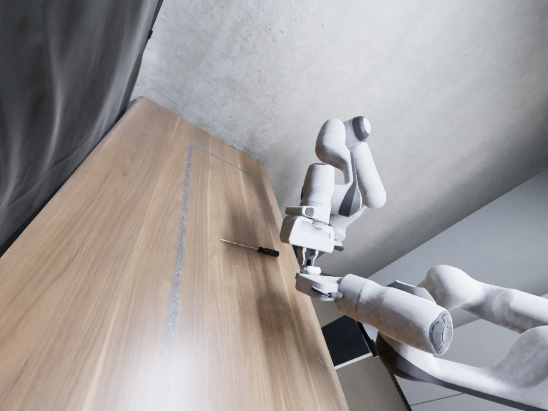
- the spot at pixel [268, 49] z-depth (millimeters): 933
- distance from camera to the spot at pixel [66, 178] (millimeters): 470
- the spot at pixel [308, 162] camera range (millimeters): 1410
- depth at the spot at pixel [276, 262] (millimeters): 734
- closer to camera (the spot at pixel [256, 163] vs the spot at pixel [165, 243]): spot at pixel [165, 243]
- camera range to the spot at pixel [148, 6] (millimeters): 602
